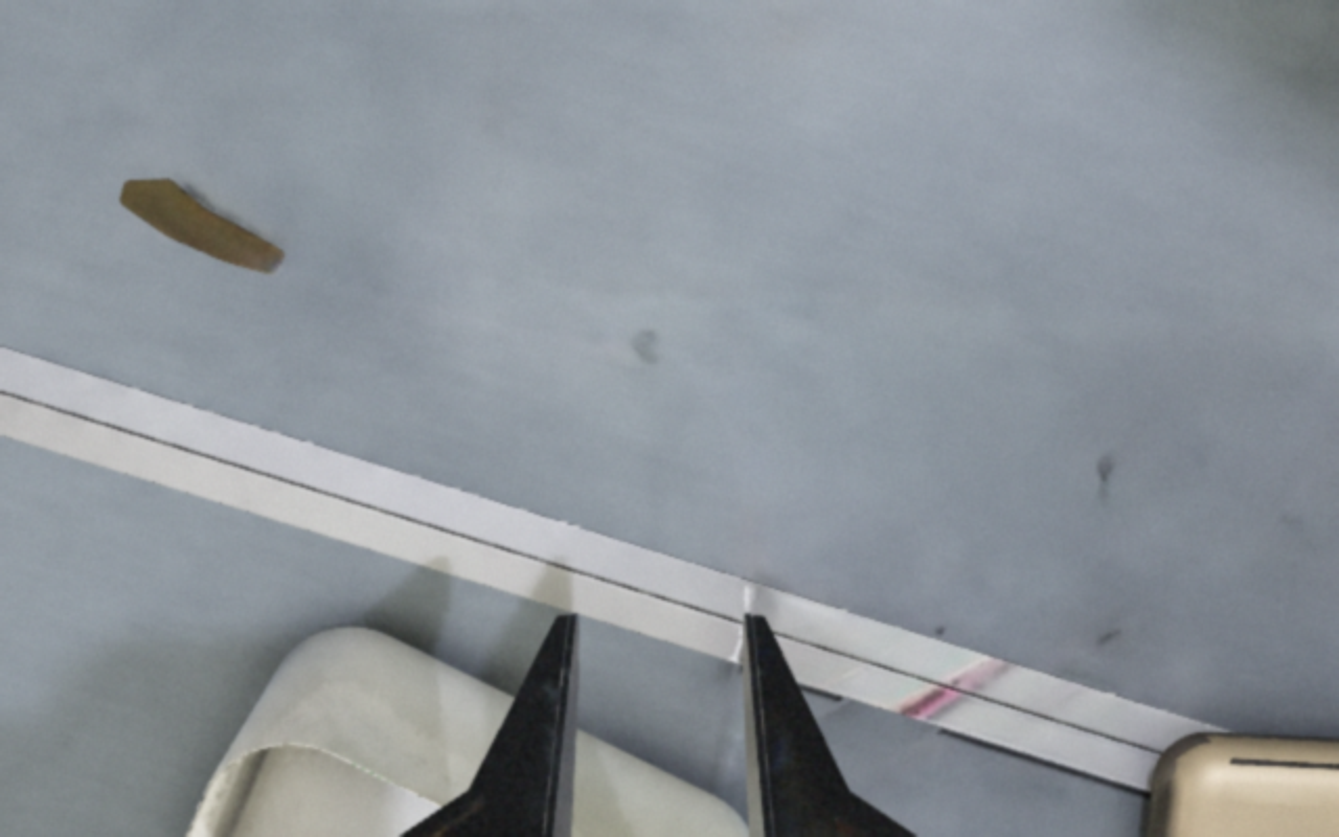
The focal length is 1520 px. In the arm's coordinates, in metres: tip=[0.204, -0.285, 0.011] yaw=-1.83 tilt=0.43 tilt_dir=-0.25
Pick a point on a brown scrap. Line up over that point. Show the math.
Brown scrap: pixel (180, 212)
Spot straight below the gripper: (666, 454)
Gap right in the picture: about -0.072 m
Gap up in the picture: about 0.036 m
Picture right, in the arm's axes = (cos(yaw), sin(yaw)) = (cos(-1.83), sin(-1.83)) = (-0.256, -0.967)
Picture up, in the arm's axes = (-sin(yaw), cos(yaw)) = (0.967, -0.256)
Move = gap right * picture right + gap up * picture up = -0.072 * (-0.256, -0.967) + 0.036 * (0.967, -0.256) = (0.053, 0.060) m
Target = tip + move = (0.204, -0.285) + (0.053, 0.060) = (0.257, -0.225) m
Distance to move = sqrt(0.053^2 + 0.060^2) = 0.080 m
Already lined up (within 0.02 m)? 0.080 >= 0.02, so no
